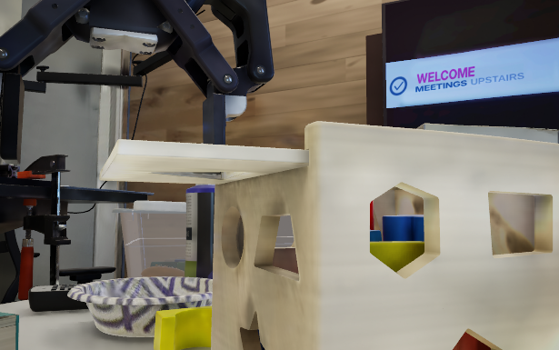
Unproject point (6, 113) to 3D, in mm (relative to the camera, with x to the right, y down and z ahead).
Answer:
(-116, -26, 204)

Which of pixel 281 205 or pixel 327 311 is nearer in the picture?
pixel 327 311

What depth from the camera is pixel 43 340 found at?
1.347 feet

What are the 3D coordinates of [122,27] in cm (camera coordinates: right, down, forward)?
(-7.4, -7.0, 22.7)

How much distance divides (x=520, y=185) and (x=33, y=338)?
0.403m

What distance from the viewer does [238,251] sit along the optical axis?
294mm

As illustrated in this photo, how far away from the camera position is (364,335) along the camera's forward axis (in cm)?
17.5

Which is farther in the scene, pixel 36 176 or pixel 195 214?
pixel 36 176

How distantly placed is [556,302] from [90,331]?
38.6 centimetres

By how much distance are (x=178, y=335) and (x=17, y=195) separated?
395mm

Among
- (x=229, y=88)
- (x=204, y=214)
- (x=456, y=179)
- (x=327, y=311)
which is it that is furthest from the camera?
(x=204, y=214)

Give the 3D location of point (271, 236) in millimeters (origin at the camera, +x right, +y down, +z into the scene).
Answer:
(-4, 29, 228)

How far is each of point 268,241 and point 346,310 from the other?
65 millimetres

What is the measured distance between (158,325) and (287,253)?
0.442 feet

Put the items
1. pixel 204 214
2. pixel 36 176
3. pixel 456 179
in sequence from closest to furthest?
pixel 456 179, pixel 204 214, pixel 36 176

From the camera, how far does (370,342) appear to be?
0.576ft

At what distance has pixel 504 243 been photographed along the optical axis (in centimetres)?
25.2

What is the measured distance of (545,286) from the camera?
8.37 inches

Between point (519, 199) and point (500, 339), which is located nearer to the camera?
point (500, 339)

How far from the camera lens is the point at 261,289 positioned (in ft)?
0.717

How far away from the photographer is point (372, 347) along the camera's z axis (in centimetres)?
17.6

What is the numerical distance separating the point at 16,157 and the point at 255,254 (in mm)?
113

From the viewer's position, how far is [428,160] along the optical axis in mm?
193
